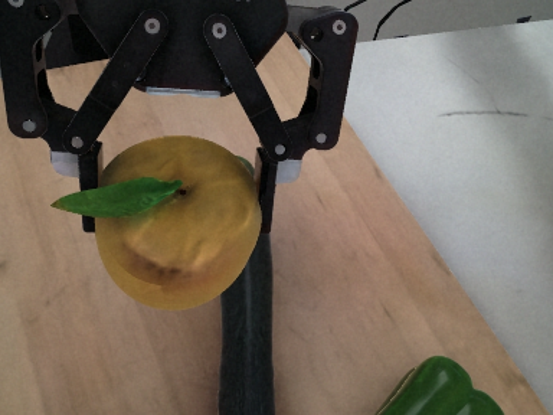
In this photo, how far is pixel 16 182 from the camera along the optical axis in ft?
1.46

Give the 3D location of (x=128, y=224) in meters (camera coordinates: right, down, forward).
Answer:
(-0.061, 0.007, 0.237)

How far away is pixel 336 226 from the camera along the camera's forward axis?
464mm

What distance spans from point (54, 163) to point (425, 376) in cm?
23.7

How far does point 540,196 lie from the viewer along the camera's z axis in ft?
1.78

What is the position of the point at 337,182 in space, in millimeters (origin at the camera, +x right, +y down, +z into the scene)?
(53, -22, 491)

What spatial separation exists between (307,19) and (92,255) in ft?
0.86

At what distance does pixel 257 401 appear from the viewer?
1.102ft

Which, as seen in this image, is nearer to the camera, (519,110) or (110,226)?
(110,226)

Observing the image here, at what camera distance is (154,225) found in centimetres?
23.7

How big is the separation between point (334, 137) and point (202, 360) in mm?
204

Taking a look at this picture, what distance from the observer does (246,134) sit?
1.667 ft

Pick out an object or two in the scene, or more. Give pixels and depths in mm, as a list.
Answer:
- yellow fruit (159, 211): 240 mm

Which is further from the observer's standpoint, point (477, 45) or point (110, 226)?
point (477, 45)

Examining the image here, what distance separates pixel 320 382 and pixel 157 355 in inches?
4.40

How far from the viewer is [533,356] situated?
0.44m

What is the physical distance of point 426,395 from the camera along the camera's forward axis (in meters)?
0.33

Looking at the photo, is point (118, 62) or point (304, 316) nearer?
point (118, 62)
